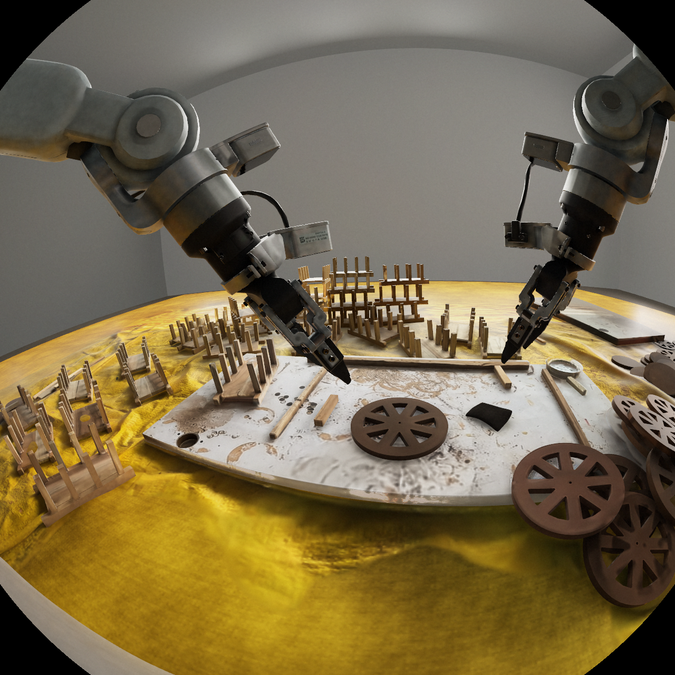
[request] Pick the farther one: the point at (443,414) or the point at (368,481). Answer in a sentence.
[reply] The point at (443,414) is further away.
[request] In this picture, how far from the camera is the brown spoked wheel at pixel (382,449)? Answer in a sentence.
[reply] The brown spoked wheel at pixel (382,449) sits about 31.8 cm away.
[request] Would you say the point at (620,410) or the point at (528,364) is farther from the camera? Answer in a sentence.
[reply] The point at (528,364) lies farther out.
[request] Checking: how far is the point at (206,450) from my camera right now? Tell me briefly.
[reply] Roughly 34.1 cm from the viewpoint.
[request] ok so the point at (357,432) and the point at (575,256), which one is further away from the camera in this shot
Answer in a sentence.
[reply] The point at (357,432) is more distant.
